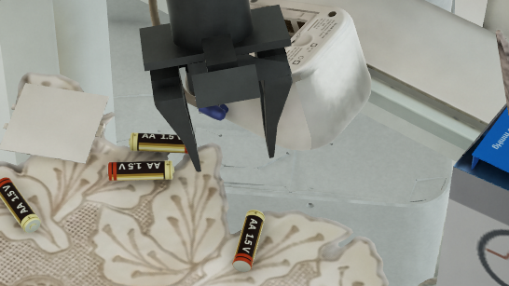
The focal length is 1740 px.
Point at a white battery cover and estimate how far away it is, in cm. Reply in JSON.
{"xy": [69, 119], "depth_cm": 135.8}
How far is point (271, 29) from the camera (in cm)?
120.5
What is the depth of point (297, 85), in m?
1.301
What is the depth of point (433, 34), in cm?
142.8
